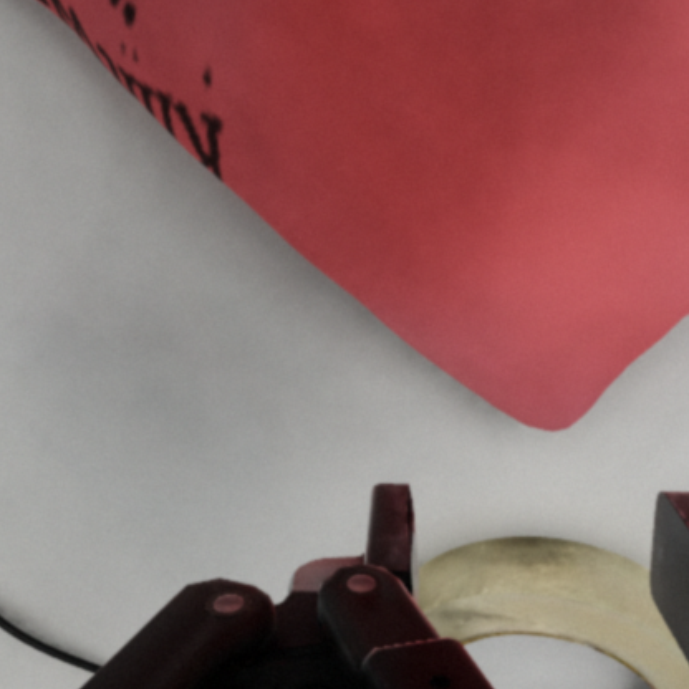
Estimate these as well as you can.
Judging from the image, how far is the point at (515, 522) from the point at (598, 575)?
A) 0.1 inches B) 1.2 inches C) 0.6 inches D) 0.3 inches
B) 1.2 inches
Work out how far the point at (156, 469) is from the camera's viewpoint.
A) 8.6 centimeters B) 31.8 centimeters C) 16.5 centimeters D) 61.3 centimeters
B) 31.8 centimeters
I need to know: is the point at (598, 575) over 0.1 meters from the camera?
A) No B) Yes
B) Yes
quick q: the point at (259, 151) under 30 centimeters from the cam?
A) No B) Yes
B) Yes
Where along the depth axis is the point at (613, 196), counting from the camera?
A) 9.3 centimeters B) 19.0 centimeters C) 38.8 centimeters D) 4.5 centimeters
B) 19.0 centimeters
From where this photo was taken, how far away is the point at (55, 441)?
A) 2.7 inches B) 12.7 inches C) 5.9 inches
B) 12.7 inches
